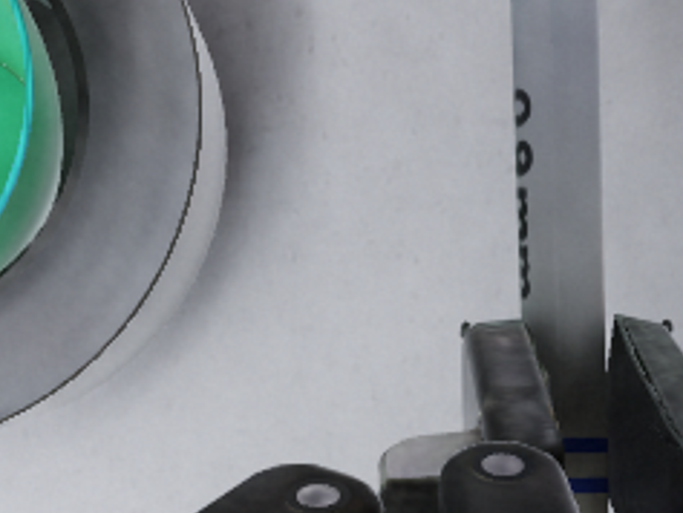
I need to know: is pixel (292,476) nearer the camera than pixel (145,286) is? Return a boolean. True
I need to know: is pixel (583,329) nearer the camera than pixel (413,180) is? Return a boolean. True
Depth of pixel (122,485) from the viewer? About 26.9 centimetres.
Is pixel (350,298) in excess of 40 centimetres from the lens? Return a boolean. False
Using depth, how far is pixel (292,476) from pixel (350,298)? About 14.8 centimetres.
